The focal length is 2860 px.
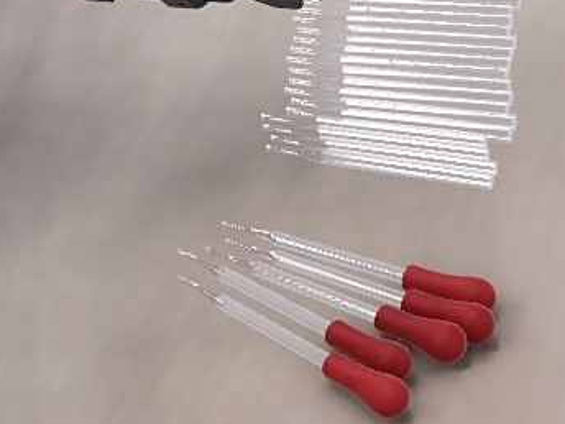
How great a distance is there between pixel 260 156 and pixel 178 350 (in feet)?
0.42

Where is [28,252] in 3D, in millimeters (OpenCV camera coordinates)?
(-101, 16, 1137)

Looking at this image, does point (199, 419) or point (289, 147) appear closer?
point (199, 419)

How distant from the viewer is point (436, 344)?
41.87 inches

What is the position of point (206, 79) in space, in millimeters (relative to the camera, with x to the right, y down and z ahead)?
(-33, -57, 1232)

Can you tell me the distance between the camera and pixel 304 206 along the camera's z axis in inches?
45.49

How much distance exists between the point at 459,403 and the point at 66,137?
0.777ft

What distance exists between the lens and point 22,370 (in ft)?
3.53

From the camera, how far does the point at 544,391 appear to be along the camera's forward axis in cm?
105.8

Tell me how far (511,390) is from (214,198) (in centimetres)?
16.9

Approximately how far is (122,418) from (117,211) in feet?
0.42

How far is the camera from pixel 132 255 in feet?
3.72

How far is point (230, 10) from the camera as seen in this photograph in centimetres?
127.5

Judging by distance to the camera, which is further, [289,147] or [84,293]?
[289,147]

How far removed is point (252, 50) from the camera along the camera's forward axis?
1249 mm

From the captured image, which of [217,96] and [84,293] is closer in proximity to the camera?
[84,293]

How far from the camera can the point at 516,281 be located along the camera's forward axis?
43.75 inches
